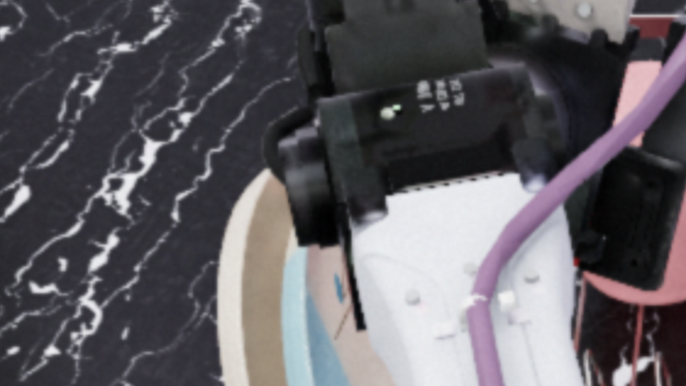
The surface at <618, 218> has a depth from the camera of 1.04 metres.
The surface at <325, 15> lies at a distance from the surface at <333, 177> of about 0.11 metres.
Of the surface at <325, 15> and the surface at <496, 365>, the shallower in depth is the surface at <496, 365>.
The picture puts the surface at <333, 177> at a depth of 0.85 metres.
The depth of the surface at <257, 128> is 1.61 metres.
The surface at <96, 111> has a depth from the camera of 1.64 metres.
